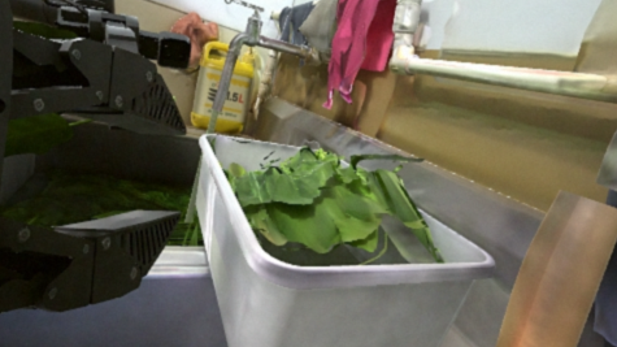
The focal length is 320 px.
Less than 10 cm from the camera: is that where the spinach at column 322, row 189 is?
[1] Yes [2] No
[2]
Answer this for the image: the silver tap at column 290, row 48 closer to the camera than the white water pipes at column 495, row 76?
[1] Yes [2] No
[2]
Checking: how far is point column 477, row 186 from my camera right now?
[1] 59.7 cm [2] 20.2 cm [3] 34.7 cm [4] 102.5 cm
[3]
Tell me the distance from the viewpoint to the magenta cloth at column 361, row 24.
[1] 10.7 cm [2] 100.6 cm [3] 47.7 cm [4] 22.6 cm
[3]
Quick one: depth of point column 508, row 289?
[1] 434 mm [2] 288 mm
[2]
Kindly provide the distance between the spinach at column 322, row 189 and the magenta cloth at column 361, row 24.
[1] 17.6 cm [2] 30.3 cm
[2]
